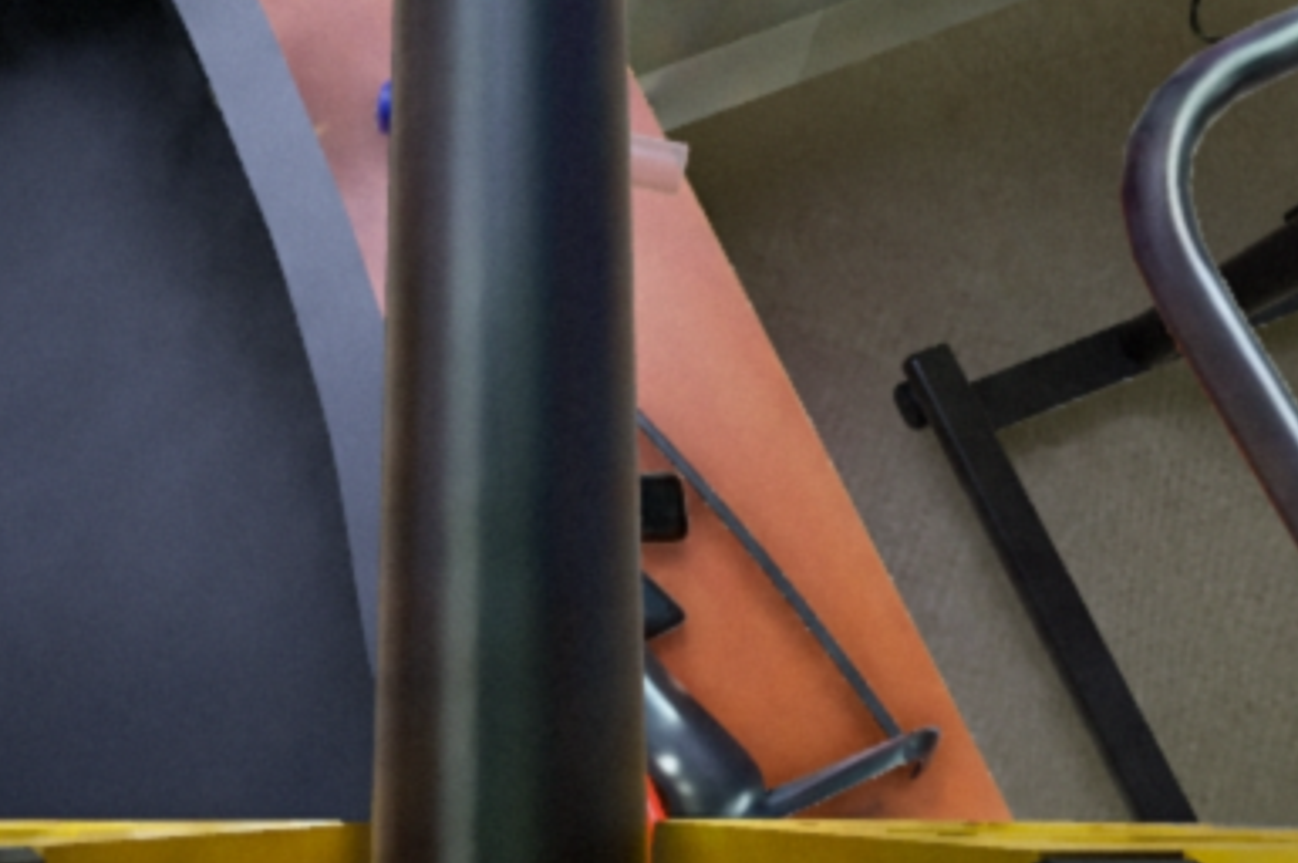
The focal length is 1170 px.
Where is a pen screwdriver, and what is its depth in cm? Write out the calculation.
Location: (500, 406)
Edges: (384, 391), (637, 391)
Span in pixels = 637 - 384 = 253 px
Physical span ≈ 1.8 cm
Distance = focal length × physical span / span in pixels = 1170 × 1.8 / 253 = 8.3 cm
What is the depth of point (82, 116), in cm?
39.0
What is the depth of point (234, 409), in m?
0.36
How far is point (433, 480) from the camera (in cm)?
8.0
